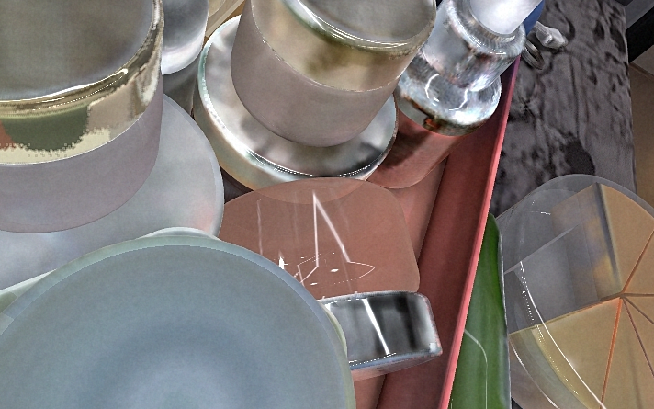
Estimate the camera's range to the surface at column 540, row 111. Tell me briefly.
The camera is 218 mm from the surface at column 540, row 111.
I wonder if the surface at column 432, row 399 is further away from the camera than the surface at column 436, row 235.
No
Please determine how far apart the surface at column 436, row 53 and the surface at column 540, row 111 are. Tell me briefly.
The distance is about 119 mm.
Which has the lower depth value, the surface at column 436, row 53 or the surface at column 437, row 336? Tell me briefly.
The surface at column 437, row 336.
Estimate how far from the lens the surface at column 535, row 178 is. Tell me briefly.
Depth: 198 mm.
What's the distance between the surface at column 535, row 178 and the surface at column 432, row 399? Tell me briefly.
Around 124 mm, point to point.
